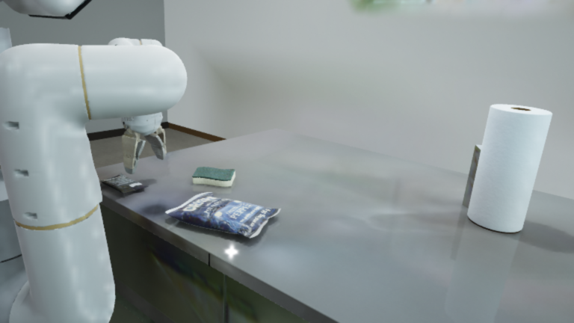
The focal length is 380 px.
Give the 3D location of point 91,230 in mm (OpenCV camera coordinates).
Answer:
(-295, 104, 571)

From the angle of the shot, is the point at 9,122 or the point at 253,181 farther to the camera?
the point at 253,181

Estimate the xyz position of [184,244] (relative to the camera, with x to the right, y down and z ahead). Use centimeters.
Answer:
(-20.6, 16.7, 76.1)

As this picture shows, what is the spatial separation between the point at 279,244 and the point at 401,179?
57.8 cm

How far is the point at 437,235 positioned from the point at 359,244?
0.196m

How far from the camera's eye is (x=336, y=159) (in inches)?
52.68

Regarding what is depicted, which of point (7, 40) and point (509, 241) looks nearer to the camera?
point (7, 40)

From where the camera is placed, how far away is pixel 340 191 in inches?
41.36

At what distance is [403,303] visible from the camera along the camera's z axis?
23.97 inches

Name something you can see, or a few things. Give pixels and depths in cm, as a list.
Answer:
- blue potato chips bag (224, 209): 80.9 cm
- snack bar (131, 185): 96.0 cm

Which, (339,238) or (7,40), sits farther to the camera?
(339,238)

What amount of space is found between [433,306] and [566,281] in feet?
0.975

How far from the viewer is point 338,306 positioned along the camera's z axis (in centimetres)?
59.3

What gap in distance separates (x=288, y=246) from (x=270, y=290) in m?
0.132

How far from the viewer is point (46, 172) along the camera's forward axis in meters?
0.496

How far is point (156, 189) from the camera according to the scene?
98.1cm

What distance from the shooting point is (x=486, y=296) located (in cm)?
64.2

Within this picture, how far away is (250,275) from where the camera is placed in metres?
0.657
